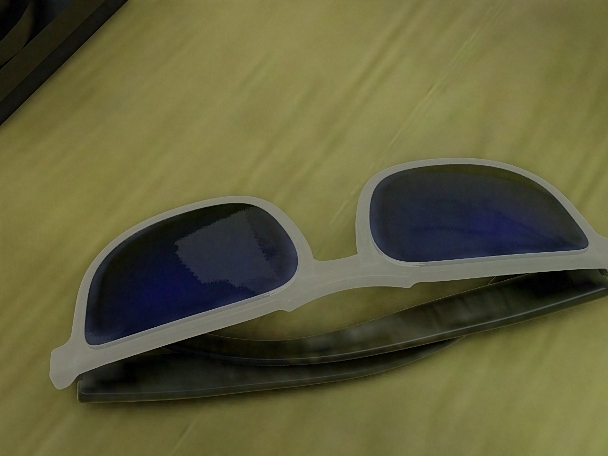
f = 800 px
> does the spot at pixel (170, 137) exceed 100mm in distance from the camera
(Y/N)
Y
> What depth does the camera see the spot at pixel (207, 97) at?
246mm
> Measure how far the white frame blue sunglasses at (540, 244) and the spot at pixel (187, 52) are from each other.
125mm
> For this image, determine the depth of the spot at pixel (66, 257).
219mm
> Could you check if the white frame blue sunglasses at (540, 244) is closer to the camera than 300mm? (Y/N)
Y
> Give the depth of the spot at pixel (581, 74) relative to the camera.
259mm
> Which of the spot at pixel (187, 52) and the spot at pixel (490, 381) is at the greater distance from the camera?
the spot at pixel (187, 52)
> Find the depth of the spot at pixel (172, 121).
241mm
